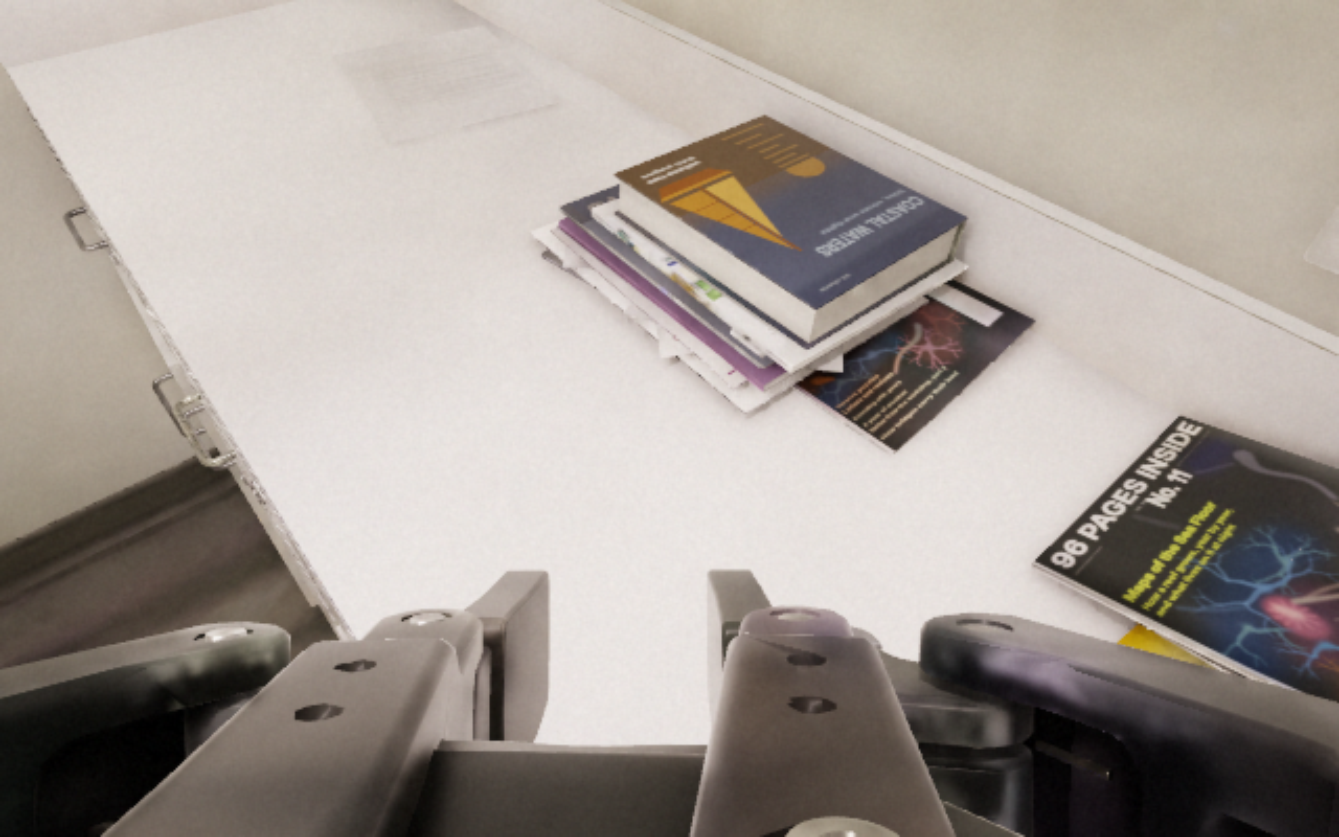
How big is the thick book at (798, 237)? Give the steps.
True span ≈ 25.4 cm
Edges: (646, 161), (903, 291)
Span in pixels = √((903 - 646)² + (291 - 161)²) = 288 px
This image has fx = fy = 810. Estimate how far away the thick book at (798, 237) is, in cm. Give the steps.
Depth = focal length · true span / span in pixels = 810 · 25.4 / 288 = 71.4 cm
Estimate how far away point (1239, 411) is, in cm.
59.6
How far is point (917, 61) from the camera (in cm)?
69.1
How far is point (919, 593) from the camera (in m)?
0.522
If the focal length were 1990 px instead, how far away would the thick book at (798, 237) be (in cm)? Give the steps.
Depth = focal length · true span / span in pixels = 1990 · 25.4 / 288 = 175.5 cm
